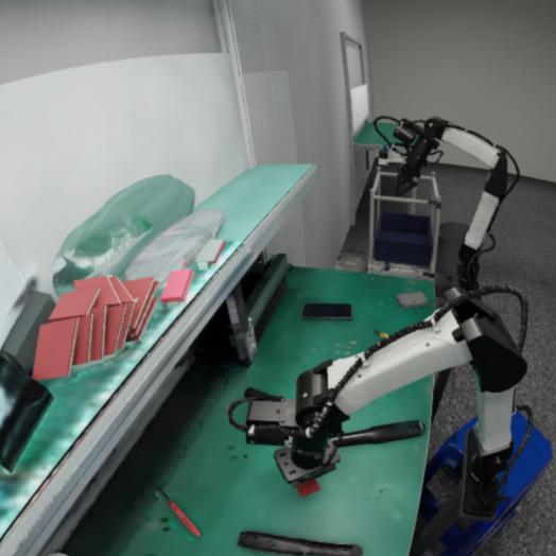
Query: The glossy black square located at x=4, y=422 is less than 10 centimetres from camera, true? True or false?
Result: False
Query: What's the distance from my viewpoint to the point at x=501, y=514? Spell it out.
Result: Seventy-eight centimetres
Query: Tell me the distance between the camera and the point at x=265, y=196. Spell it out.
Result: Ninety centimetres
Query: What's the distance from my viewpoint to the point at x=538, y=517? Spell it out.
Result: One hundred ten centimetres
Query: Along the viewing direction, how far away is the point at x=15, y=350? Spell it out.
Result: Thirty-nine centimetres
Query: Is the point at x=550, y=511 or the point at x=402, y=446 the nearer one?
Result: The point at x=402, y=446
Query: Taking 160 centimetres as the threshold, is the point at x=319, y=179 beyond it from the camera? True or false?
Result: True
